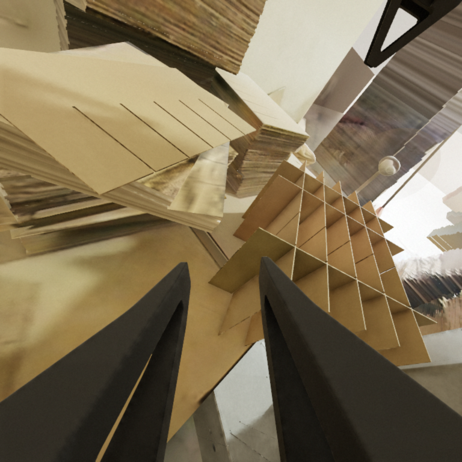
Which is closest to the gripper fingers — pixel x=26, y=246 or the beige slotted strip at x=29, y=106?
the beige slotted strip at x=29, y=106
In this picture, pixel x=255, y=238 is left of the gripper or right?
right
Estimate the left/right move needed to align the gripper with pixel x=195, y=84. Report lengths in centimeters. Roughly is fine.
left: 6 cm
Tell me how much farther the gripper must advance to line up with pixel x=255, y=238. Report lengths in centimeters. Roughly is fine.
approx. 16 cm
